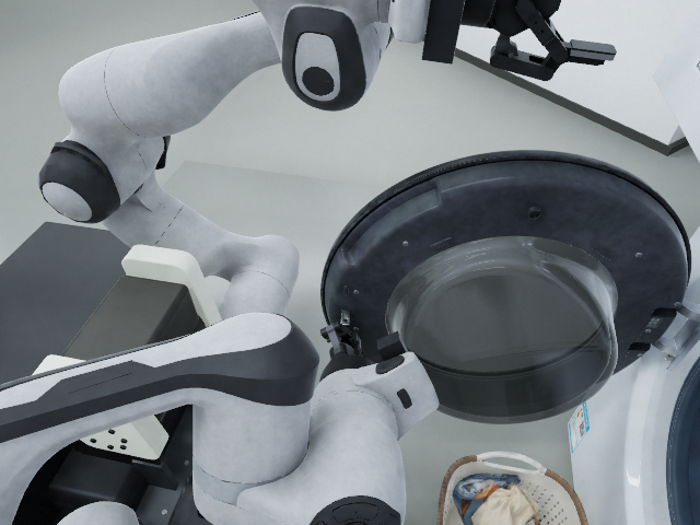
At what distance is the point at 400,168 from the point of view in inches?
69.23

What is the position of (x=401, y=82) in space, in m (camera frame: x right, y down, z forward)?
(0.251, -0.868, 2.295)

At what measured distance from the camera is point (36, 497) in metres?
0.698

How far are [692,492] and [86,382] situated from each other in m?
0.734

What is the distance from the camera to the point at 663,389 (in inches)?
26.98

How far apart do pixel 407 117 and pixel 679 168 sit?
1.051 meters

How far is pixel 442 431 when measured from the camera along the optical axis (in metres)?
1.028

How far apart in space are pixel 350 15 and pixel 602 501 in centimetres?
81.6

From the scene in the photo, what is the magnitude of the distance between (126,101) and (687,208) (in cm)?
173.6

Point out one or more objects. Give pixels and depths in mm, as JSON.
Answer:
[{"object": "white basket", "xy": [576, 509], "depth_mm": 776}, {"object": "black washing machine door", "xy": [578, 246], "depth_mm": 542}]

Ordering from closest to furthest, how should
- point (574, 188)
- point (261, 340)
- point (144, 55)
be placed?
point (261, 340) < point (574, 188) < point (144, 55)

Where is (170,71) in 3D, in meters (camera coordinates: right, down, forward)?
(-0.201, -0.213, 0.532)

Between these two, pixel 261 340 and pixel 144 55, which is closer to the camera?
pixel 261 340

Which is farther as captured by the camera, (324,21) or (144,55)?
(144,55)

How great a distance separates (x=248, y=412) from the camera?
13.59 inches

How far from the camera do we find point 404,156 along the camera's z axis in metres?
1.818

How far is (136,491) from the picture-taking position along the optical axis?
2.430 feet

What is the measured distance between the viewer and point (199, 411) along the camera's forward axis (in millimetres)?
361
